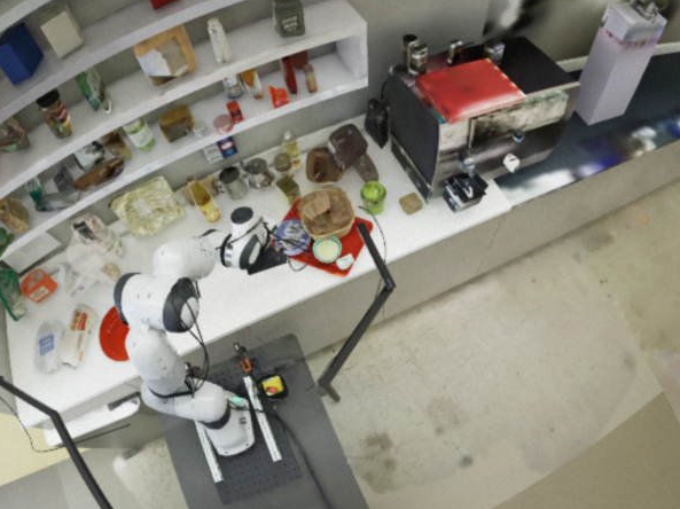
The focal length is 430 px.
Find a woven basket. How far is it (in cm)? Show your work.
Pixel: (323, 232)
Endpoints: (301, 222), (353, 205)
Span in the image = sqrt((353 - 301)^2 + (222 - 205)^2) = 55 px
Actual span ≈ 21.2 cm
Depth = focal length * actual span / span in the image = 430 * 21.2 / 55 = 165.7 cm
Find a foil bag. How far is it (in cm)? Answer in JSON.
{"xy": [142, 208], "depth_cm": 156.8}
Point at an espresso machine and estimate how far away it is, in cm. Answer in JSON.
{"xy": [485, 140], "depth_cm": 140.1}
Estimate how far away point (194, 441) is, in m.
1.34
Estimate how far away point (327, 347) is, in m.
2.44
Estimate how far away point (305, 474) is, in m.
1.33
